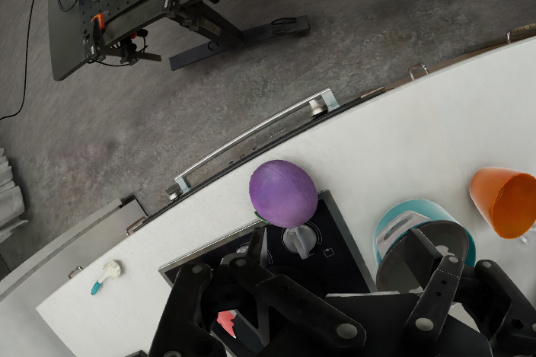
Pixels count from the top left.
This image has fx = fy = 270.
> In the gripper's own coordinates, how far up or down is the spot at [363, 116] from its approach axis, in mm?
Move the gripper 70 mm up.
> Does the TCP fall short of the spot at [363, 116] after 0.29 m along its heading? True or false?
False.
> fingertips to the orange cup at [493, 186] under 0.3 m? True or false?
True.
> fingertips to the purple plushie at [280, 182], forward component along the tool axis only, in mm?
104 mm along the approach axis.
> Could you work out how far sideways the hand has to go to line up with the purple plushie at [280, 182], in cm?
Close to 3.9 cm to the left.
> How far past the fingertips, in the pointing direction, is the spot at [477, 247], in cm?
I'd say 13.0 cm.
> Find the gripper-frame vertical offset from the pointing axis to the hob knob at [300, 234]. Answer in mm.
Move 74 mm down.
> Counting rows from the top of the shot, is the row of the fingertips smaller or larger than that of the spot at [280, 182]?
The row number is larger for the fingertips.
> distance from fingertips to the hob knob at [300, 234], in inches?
My estimate: 6.4 in.
